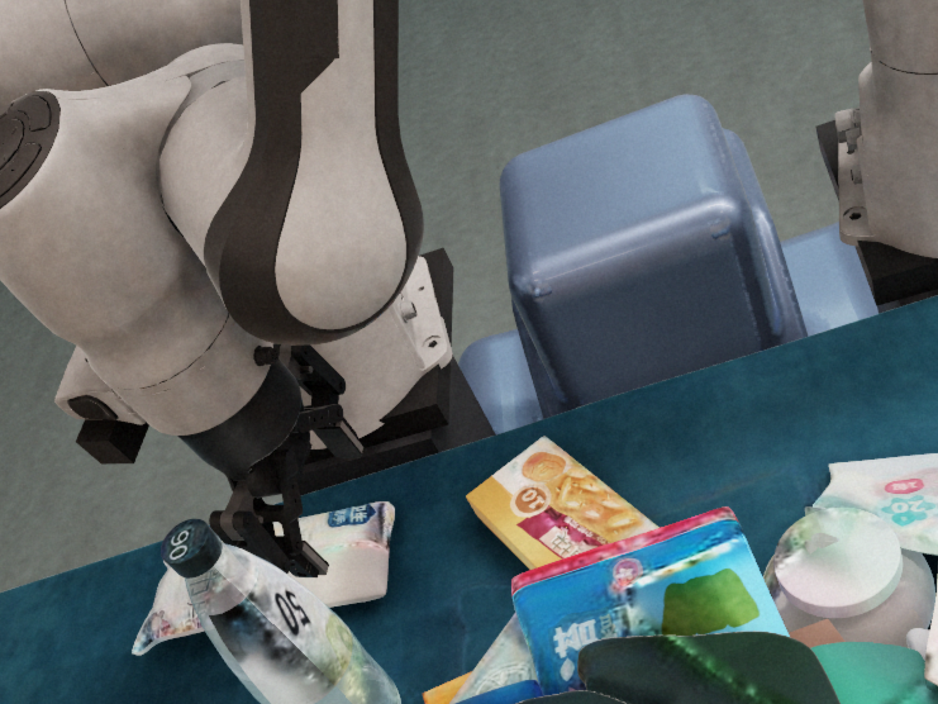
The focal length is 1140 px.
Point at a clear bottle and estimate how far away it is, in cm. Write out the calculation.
Pixel: (293, 633)
Edges: (248, 688), (333, 611)
Apparent size = sqrt((333 - 248)^2 + (688 - 611)^2) = 115 px
Physical size ≈ 6.5 cm
Distance = focal length * physical size / apparent size = 1140 * 6.5 / 115 = 64.4 cm
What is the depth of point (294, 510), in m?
0.706
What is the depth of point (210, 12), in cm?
66.3
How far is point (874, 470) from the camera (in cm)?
68.7
